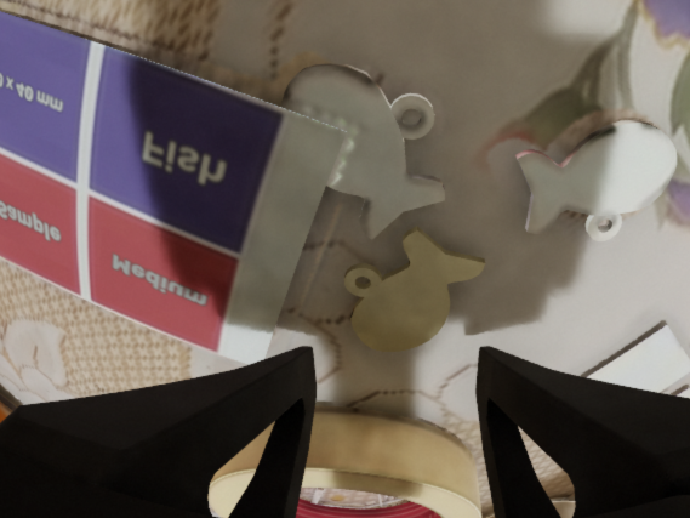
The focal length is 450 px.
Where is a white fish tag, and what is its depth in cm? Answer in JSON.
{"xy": [365, 159], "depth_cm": 9.3}
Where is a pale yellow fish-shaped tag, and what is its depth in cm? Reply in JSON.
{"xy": [380, 316], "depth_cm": 11.4}
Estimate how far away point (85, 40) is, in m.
0.079
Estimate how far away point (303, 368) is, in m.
0.092
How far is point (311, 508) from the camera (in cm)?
17.5
